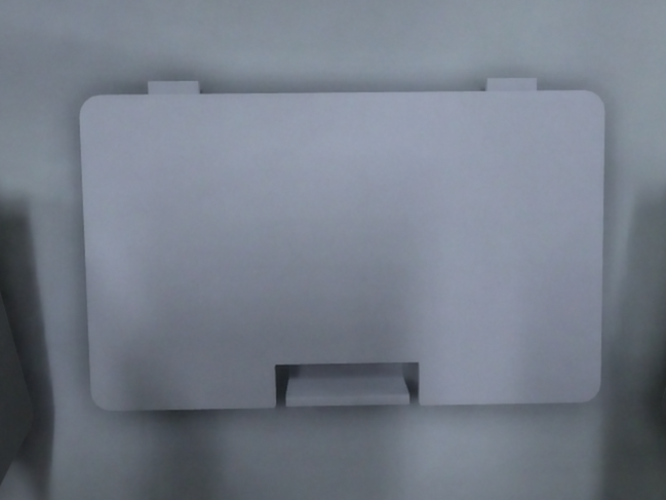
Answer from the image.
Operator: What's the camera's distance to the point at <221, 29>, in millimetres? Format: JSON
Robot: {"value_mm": 76}
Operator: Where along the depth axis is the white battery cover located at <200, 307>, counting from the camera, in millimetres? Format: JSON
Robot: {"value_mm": 73}
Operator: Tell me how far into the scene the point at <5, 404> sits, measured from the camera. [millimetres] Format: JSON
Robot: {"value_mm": 68}
